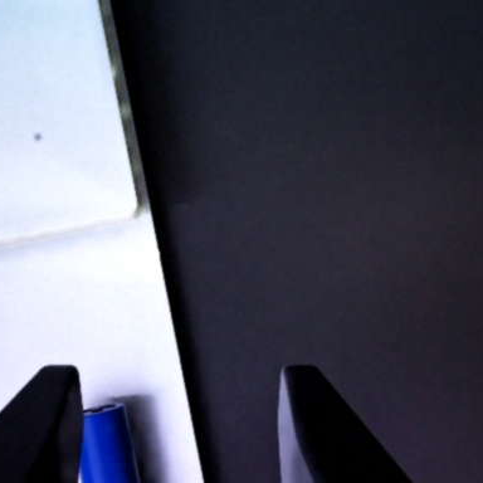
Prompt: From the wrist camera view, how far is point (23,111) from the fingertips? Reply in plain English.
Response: 0.125 metres from the fingertips.

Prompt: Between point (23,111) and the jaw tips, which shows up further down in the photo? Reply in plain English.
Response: The jaw tips are further down in the photo.

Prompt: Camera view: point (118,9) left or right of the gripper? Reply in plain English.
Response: Left, I think.

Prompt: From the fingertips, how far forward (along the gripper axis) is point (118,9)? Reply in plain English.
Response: Roughly 0.153 metres ahead of the tips.

